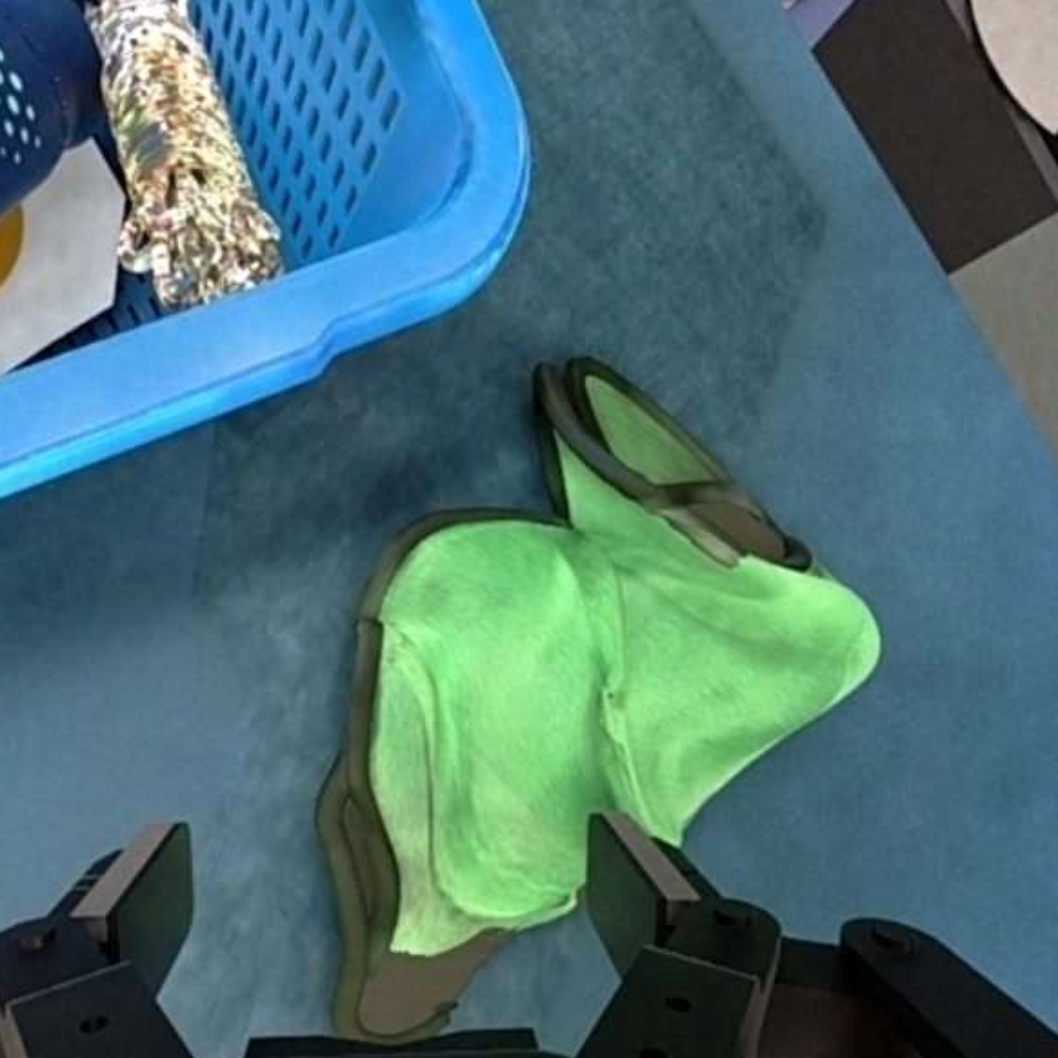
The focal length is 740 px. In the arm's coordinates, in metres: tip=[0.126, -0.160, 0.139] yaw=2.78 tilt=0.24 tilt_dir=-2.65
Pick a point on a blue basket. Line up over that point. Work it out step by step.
Blue basket: at (133, 391)
Going straight down, the gripper lands at: (341, 775)
Offset right in the image ~ -0.049 m
Offset up in the image ~ 0.094 m
Image right, in the arm's axes = (cos(yaw), sin(yaw)) = (cos(2.78), sin(2.78)) = (-0.935, 0.354)
Image up, in the arm's axes = (-sin(yaw), cos(yaw)) = (-0.354, -0.935)
Move = offset right * image right + offset up * image up = -0.049 * (-0.935, 0.354) + 0.094 * (-0.354, -0.935) = (0.013, -0.105) m
Goal = tip + move = (0.126, -0.160) + (0.013, -0.105) = (0.139, -0.265) m
Length of the move = sqrt(0.013**2 + (-0.105)**2) = 0.106 m
Already lined up (within 0.02 m)? 0.106 >= 0.02, so no
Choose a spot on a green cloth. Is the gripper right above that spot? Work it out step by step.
Green cloth: at (471, 646)
Going straight down, the gripper lands at: (341, 775)
Offset right in the image ~ 0.038 m
Offset up in the image ~ 0.043 m
Image right, in the arm's axes = (cos(yaw), sin(yaw)) = (cos(2.78), sin(2.78)) = (-0.935, 0.354)
Image up, in the arm's axes = (-sin(yaw), cos(yaw)) = (-0.354, -0.935)
Move = offset right * image right + offset up * image up = 0.038 * (-0.935, 0.354) + 0.043 * (-0.354, -0.935) = (-0.051, -0.027) m
Goal = tip + move = (0.126, -0.160) + (-0.051, -0.027) = (0.075, -0.187) m
Length of the move = sqrt((-0.051)**2 + (-0.027)**2) = 0.058 m
Lined up (within 0.02 m)? 0.058 >= 0.02, so no
